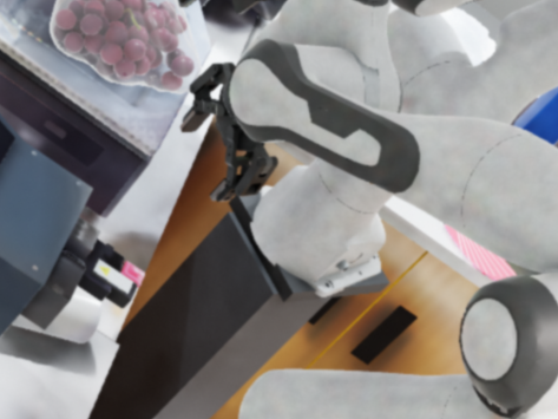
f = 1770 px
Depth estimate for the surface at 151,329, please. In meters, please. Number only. 2.58
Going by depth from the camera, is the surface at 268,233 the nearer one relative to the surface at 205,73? no
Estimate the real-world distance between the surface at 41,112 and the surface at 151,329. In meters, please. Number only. 0.50
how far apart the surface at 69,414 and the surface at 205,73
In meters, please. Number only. 0.43
